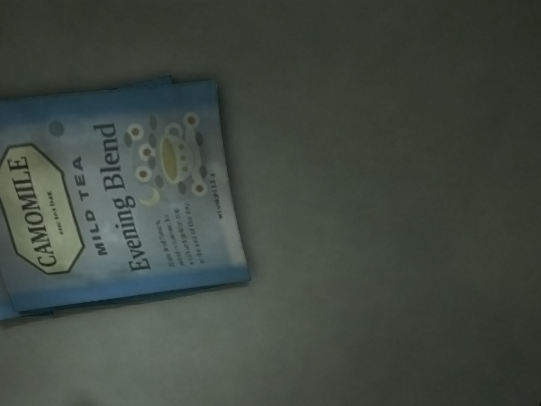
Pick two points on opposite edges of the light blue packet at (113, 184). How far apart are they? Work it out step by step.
Physical size ≈ 6.5 cm
Edges: (101, 91), (128, 296)
Size in pixels = √((128 − 101)² + (296 − 91)²) = 207 px
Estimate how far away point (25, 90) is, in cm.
12.3
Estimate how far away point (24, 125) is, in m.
0.12
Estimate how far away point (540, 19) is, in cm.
11.0
